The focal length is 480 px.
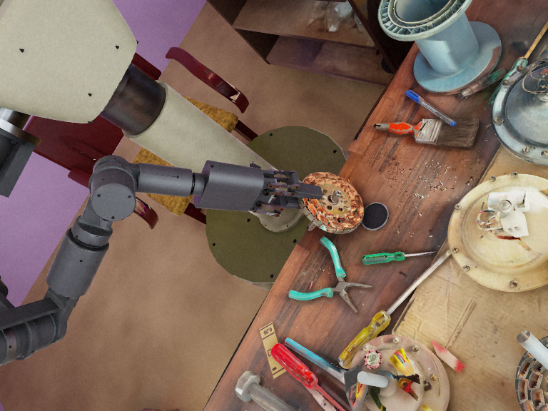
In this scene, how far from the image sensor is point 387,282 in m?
0.826

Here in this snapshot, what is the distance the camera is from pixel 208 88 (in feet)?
8.839

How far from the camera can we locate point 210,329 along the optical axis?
6.599 feet

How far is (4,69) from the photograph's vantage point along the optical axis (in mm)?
813

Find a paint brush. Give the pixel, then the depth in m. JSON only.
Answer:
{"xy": [428, 132], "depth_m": 0.877}

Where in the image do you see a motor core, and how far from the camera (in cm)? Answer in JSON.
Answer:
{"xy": [342, 198], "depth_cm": 88.7}

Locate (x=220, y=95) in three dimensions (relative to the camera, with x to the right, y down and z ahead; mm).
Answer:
(-295, -600, 2607)

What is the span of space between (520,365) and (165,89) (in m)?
0.886

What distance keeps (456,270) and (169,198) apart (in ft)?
3.855

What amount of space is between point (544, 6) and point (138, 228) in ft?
7.083

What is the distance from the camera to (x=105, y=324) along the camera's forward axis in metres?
2.416

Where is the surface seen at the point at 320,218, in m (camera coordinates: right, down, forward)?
(0.081, 0.023, 0.830)

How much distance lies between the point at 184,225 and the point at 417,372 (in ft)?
5.940

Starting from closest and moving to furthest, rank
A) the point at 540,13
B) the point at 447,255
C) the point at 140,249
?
the point at 447,255, the point at 540,13, the point at 140,249

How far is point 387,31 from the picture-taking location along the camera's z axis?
81.0cm

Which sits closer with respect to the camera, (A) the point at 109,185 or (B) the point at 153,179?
(A) the point at 109,185

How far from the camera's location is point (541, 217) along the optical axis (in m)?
0.660

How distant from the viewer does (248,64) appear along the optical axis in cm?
256.8

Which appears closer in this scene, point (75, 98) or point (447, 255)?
point (447, 255)

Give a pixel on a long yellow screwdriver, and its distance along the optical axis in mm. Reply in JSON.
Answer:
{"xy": [360, 340], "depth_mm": 789}
